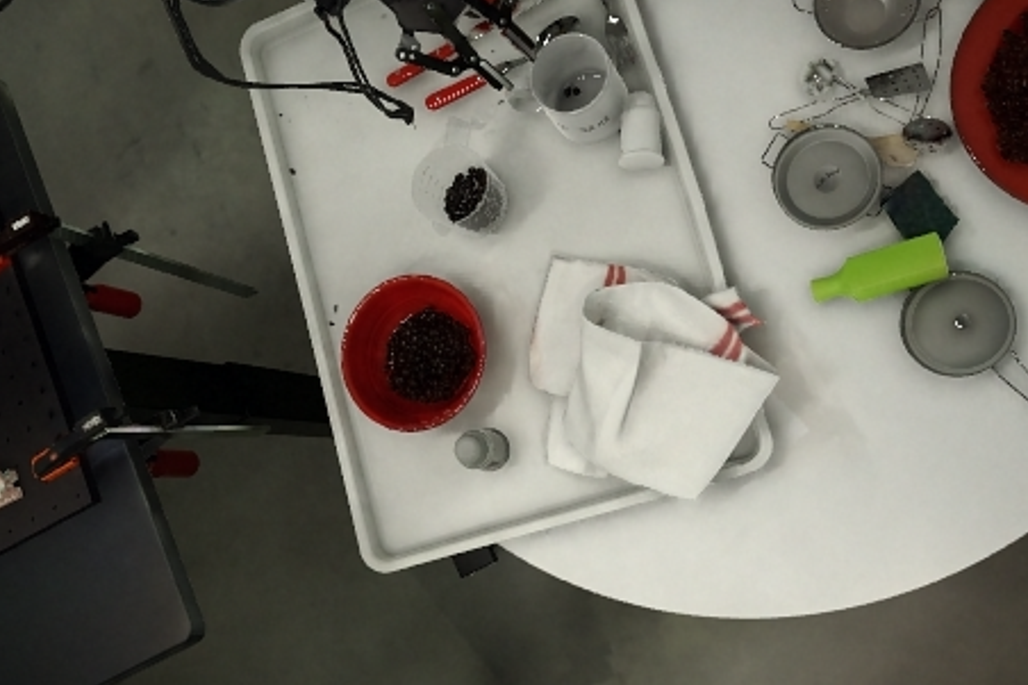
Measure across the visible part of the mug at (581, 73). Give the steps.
Actual size ~ 8.4 cm
Edges: (555, 123), (598, 43)
Size in pixels = sqrt((598 - 555)**2 + (123 - 43)**2) = 91 px
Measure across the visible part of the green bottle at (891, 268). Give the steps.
Actual size ~ 12.0 cm
Edges: (812, 291), (943, 254)
Size in pixels = sqrt((943 - 812)**2 + (291 - 254)**2) = 136 px
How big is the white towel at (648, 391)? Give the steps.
Actual size ~ 20.2 cm
Edges: (631, 482), (670, 278)
Size in pixels = sqrt((670 - 631)**2 + (482 - 278)**2) = 208 px
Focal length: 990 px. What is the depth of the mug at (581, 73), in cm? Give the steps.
Distance from the camera = focal length * actual size / size in pixels = 990 * 8.4 / 91 = 91.4 cm
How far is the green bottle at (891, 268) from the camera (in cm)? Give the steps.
Distance from the camera = focal length * actual size / size in pixels = 990 * 12.0 / 136 = 87.4 cm
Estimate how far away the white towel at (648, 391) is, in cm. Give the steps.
Distance from the camera = focal length * actual size / size in pixels = 990 * 20.2 / 208 = 96.1 cm
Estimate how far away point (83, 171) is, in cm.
211.6
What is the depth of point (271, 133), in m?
1.121
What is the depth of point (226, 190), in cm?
201.1
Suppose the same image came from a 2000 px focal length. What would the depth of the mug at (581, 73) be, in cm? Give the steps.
Distance from the camera = focal length * actual size / size in pixels = 2000 * 8.4 / 91 = 184.6 cm
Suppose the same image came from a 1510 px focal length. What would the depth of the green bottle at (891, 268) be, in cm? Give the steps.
Distance from the camera = focal length * actual size / size in pixels = 1510 * 12.0 / 136 = 133.2 cm
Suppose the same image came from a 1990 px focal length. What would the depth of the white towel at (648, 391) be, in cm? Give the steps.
Distance from the camera = focal length * actual size / size in pixels = 1990 * 20.2 / 208 = 193.3 cm
